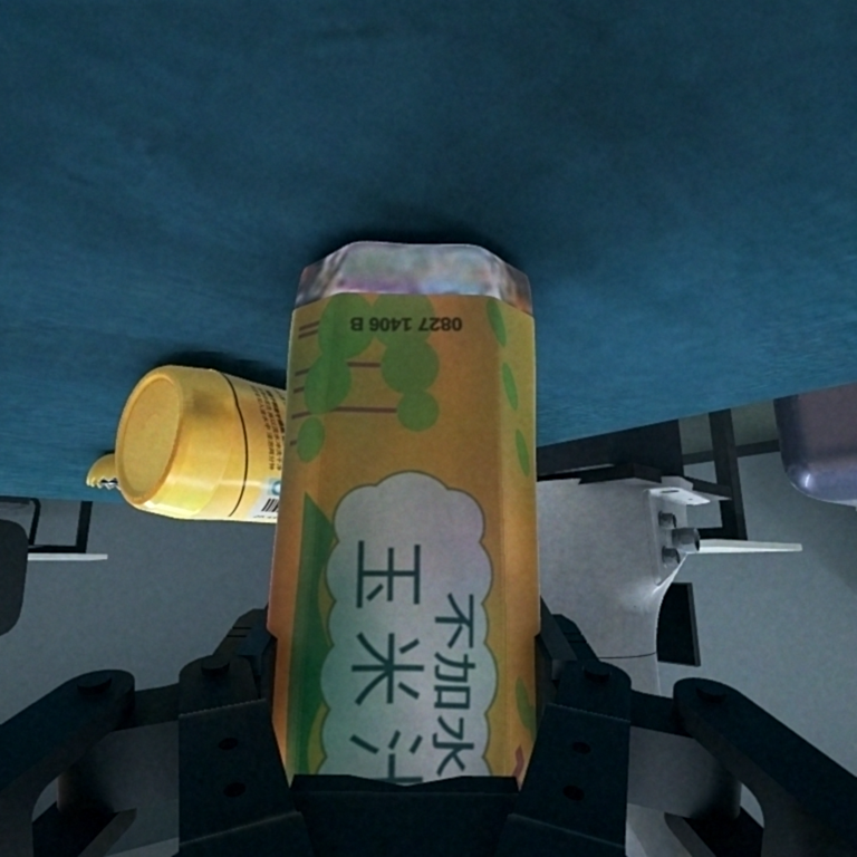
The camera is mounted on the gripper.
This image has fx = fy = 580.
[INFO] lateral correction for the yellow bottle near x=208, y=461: left
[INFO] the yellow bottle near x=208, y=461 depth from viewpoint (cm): 19.6
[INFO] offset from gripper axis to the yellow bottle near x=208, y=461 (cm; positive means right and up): -6.8, 3.6
